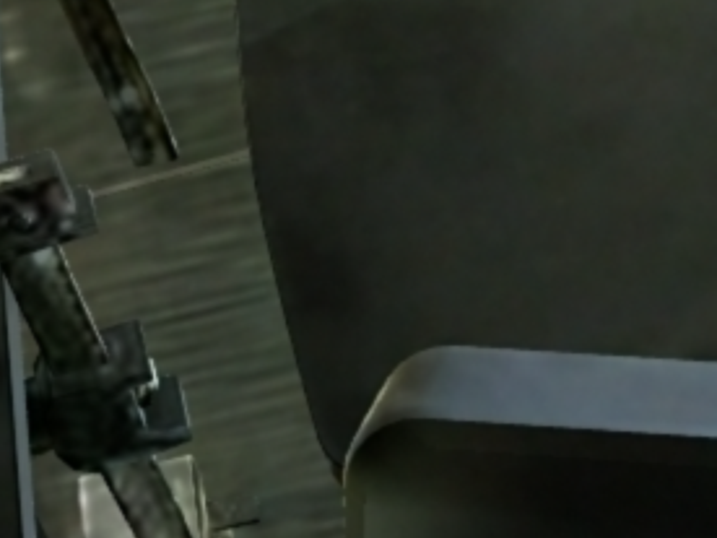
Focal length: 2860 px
> What is the distance between the camera and the spot at pixel (385, 37)?
Approximately 38.6 inches
> Judge whether the spot at pixel (700, 258) lies more than 20 inches away from the camera.
Yep
> What is the depth value of the spot at pixel (541, 269)?
Approximately 35.8 inches
> Determine whether the spot at pixel (474, 367) is located at a distance greater than 9 inches from the camera.
Yep
> What's the range from the camera to the spot at pixel (214, 204)?
Approximately 74.1 inches
> Give the depth of the spot at pixel (307, 427) relative to the camera.
Approximately 69.5 inches
